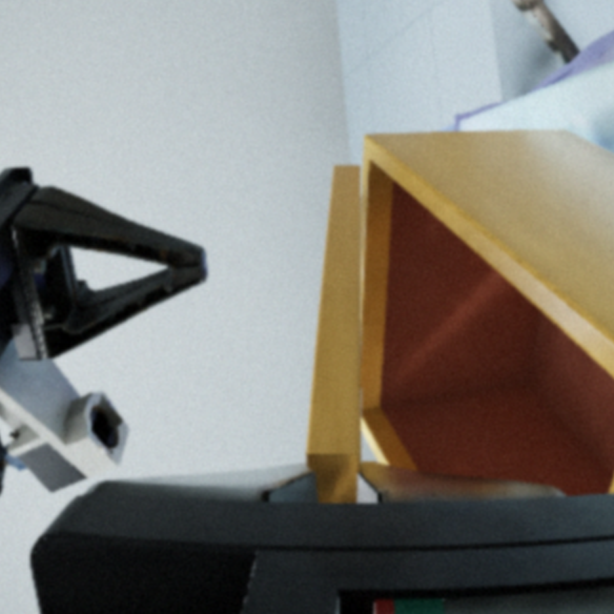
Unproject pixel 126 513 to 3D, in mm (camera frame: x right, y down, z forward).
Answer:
(-16, 19, 64)

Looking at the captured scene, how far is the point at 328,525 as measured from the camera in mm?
62

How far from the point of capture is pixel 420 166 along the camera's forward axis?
0.701ft

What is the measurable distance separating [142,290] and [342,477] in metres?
0.196

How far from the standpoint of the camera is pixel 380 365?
11.26 inches

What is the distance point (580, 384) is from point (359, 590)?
24.2 centimetres

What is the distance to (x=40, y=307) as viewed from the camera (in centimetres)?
28.3

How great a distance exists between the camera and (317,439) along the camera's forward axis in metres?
0.121

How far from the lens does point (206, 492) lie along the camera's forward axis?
7.3cm

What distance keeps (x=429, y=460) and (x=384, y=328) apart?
0.173ft

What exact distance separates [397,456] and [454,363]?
5.1 cm

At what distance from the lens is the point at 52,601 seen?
0.061 meters

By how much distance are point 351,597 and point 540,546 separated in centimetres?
1.6

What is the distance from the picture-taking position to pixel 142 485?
0.074m

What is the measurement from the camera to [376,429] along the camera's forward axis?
282 mm

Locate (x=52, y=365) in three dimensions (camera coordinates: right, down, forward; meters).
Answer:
(-0.124, 0.029, 0.343)

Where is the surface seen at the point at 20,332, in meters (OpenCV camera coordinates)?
(-0.119, 0.012, 0.288)
